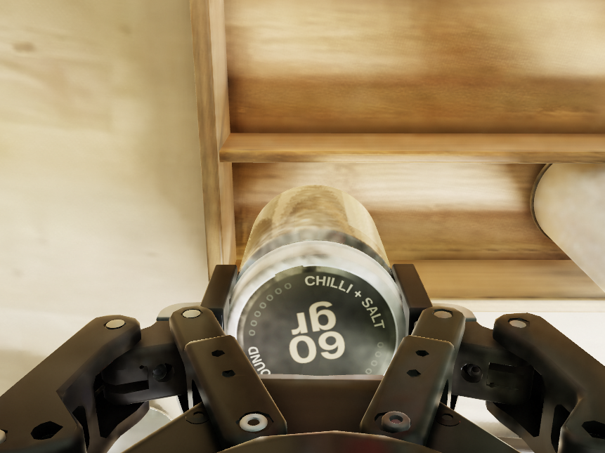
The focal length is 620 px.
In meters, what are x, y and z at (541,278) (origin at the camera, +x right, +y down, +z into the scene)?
(0.111, 0.024, 0.287)

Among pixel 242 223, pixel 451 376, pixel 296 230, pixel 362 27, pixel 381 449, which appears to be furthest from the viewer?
pixel 242 223

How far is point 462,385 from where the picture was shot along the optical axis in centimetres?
16.2

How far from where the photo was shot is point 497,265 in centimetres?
30.1

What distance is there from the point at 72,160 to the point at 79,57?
49 millimetres

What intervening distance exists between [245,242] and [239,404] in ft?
0.627

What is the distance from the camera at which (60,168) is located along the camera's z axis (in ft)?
0.998

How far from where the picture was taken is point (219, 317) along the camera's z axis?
0.567ft

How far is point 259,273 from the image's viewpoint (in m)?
0.174

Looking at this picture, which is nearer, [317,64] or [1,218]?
[317,64]

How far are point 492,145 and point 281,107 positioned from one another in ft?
0.310

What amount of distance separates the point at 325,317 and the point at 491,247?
0.508 ft

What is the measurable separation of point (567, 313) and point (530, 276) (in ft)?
0.183

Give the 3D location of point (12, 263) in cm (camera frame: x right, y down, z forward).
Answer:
(-15.0, 1.9, 32.2)

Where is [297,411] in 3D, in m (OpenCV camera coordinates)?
(-0.001, 0.038, 0.126)

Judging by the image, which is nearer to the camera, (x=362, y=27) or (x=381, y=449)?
(x=381, y=449)

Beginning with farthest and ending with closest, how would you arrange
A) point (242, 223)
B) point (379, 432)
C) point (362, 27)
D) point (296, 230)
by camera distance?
point (242, 223) > point (362, 27) > point (296, 230) > point (379, 432)

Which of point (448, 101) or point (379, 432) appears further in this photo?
point (448, 101)

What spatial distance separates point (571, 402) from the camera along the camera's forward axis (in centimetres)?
13.3

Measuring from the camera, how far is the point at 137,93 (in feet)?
0.956

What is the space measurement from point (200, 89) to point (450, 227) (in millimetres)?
138

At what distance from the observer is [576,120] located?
11.17 inches

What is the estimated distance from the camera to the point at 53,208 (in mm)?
311
